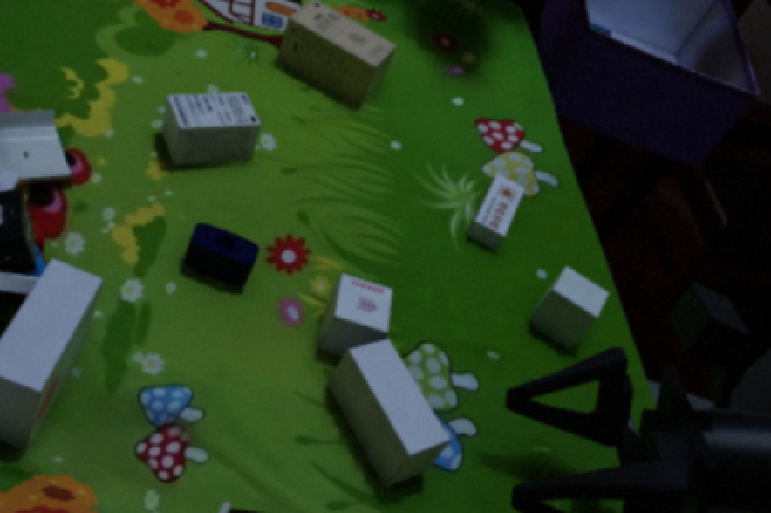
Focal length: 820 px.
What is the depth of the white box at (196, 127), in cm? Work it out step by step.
Real size ≈ 8.0 cm
Opposite edges: (162, 129), (259, 126)
Size in pixels = √((259 - 162)² + (129 - 126)²) = 97 px
Depth = focal length · real size / size in pixels = 820 · 8.0 / 97 = 67.6 cm
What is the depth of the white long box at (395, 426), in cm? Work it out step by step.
Real size ≈ 9.4 cm
Opposite edges: (350, 347), (422, 472)
Size in pixels = √((422 - 350)² + (472 - 347)²) = 144 px
Depth = focal length · real size / size in pixels = 820 · 9.4 / 144 = 53.5 cm
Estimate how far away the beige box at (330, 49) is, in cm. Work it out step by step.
Real size ≈ 10.8 cm
Opposite edges: (286, 24), (383, 79)
Size in pixels = √((383 - 286)² + (79 - 24)²) = 112 px
Depth = focal length · real size / size in pixels = 820 · 10.8 / 112 = 79.1 cm
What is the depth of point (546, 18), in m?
1.245
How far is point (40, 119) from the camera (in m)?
0.631
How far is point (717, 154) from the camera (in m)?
2.194
